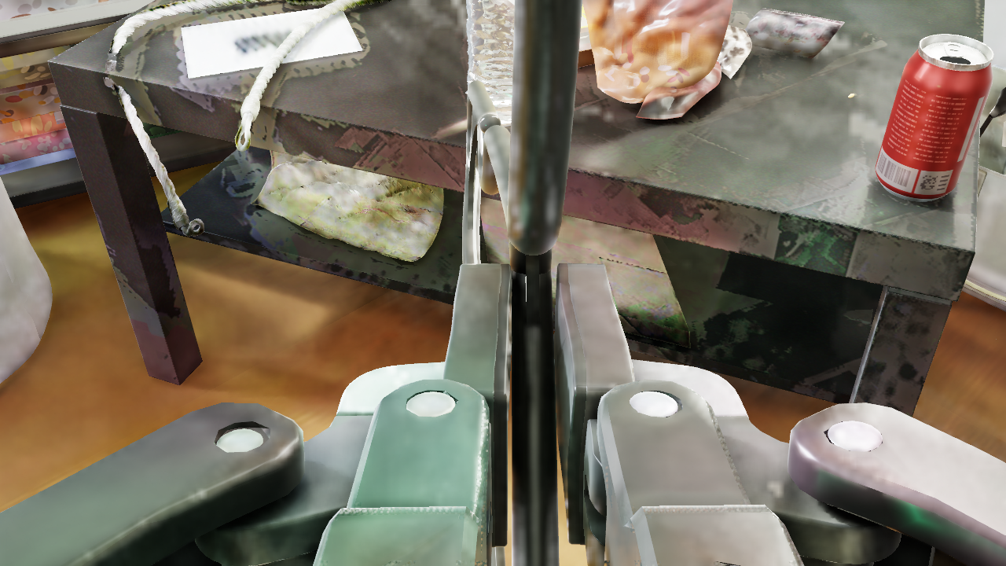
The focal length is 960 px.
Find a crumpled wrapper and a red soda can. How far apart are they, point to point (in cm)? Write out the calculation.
Crumpled wrapper: pixel (806, 32), depth ≈ 97.6 cm
Red soda can: pixel (937, 127), depth ≈ 75.1 cm
Difference across the image ≈ 13.6 cm
Depth difference = 97.6 − 75.1 = 22.5 cm
Total distance = √(difference across the image² + depth difference²) = √(13.6² + 22.5²) = 26.3 cm
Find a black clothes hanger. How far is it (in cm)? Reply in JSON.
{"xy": [534, 220], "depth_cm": 10.2}
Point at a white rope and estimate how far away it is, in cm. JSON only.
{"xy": [248, 104], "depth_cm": 90.0}
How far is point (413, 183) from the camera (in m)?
1.198
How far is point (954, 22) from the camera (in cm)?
108.5
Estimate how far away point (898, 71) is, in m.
0.989
